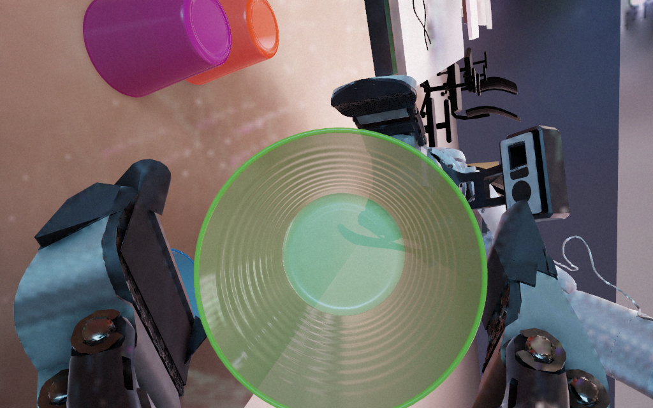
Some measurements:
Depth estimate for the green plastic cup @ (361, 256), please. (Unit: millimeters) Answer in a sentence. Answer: From where the picture was taken, the green plastic cup @ (361, 256) is about 196 mm away.
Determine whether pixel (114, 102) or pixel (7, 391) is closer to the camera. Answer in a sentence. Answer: Between pixel (114, 102) and pixel (7, 391), the one closer to the camera is pixel (7, 391).
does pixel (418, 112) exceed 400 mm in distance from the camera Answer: No.
